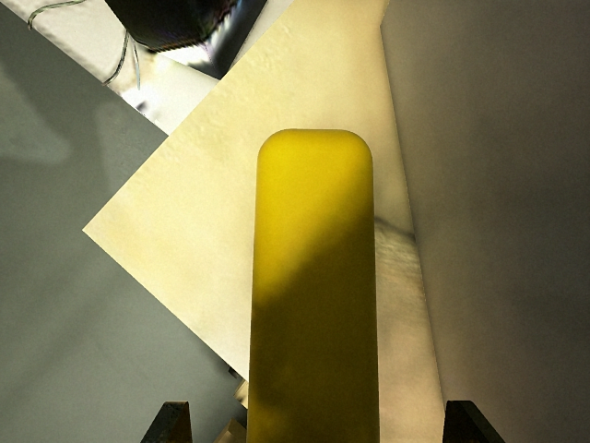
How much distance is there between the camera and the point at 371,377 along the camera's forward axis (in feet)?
0.34

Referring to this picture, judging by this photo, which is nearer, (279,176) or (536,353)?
(279,176)

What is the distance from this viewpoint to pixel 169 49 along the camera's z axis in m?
0.44

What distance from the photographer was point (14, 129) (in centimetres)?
121.5

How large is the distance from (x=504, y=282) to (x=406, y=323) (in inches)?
4.76

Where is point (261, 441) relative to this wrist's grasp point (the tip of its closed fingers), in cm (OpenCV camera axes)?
(-2.1, 2.3, 0.5)

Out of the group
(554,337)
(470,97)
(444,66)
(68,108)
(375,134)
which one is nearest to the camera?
(554,337)

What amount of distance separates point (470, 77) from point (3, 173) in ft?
6.00

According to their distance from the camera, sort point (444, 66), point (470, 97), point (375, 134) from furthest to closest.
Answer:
point (375, 134) > point (444, 66) > point (470, 97)

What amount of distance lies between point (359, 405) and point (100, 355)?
1411 millimetres

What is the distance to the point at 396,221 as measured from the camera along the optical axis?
27.2cm

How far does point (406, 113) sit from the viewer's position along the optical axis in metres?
0.26

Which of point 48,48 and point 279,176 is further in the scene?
point 48,48

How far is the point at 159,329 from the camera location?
1.10 metres

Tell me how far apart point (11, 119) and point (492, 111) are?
1905 millimetres

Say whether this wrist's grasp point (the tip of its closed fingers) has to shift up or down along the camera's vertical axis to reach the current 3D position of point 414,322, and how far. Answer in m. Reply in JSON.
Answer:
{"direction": "down", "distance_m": 0.040}

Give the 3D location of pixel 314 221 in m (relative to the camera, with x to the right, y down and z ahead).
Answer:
(0.009, 0.000, 0.109)

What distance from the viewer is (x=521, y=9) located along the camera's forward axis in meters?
0.13

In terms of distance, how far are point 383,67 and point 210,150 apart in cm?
22.6

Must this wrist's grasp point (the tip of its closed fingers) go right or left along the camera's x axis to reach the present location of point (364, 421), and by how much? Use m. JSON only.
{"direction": "right", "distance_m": 0.021}

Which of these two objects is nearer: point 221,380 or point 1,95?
point 221,380

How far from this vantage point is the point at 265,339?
10.5 centimetres

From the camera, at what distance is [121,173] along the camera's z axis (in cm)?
118.9

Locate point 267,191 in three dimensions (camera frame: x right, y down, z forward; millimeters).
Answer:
(-12, -14, 113)

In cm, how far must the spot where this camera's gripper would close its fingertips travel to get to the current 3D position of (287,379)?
1.2

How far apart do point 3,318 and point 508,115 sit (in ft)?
5.84

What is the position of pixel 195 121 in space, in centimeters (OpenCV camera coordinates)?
(-11.4, -11.5, 28.6)
